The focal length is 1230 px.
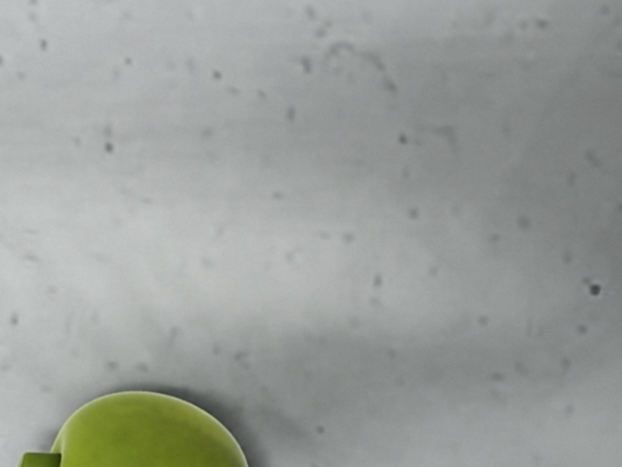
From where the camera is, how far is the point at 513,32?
318 mm

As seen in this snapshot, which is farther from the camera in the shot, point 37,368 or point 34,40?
point 37,368

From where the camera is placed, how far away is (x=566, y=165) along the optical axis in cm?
33.6

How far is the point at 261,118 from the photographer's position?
0.326m

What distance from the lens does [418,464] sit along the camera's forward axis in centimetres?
38.0

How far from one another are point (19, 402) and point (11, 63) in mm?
106

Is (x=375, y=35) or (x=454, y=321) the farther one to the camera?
(x=454, y=321)

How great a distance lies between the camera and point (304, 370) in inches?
14.27

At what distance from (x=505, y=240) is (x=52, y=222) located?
0.412 feet

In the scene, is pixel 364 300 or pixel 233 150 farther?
pixel 364 300

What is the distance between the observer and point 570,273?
0.351 m

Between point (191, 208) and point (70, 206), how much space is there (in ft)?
0.108

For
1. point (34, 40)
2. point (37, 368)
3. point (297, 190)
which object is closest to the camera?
point (34, 40)

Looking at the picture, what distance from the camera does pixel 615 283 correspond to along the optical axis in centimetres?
35.3

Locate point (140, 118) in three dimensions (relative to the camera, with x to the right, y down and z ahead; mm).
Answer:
(-45, -30, 324)

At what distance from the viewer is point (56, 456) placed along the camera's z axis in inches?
13.28

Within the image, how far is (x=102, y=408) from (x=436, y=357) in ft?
0.322

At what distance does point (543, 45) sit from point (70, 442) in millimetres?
163

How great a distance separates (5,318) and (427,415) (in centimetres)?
12.8

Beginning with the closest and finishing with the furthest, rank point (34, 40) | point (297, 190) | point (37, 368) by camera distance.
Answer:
point (34, 40) < point (297, 190) < point (37, 368)

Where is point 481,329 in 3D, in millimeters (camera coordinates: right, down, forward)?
(49, 28, 358)

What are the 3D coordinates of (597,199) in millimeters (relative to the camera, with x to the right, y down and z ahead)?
(78, -9, 341)

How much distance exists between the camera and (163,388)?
0.363m
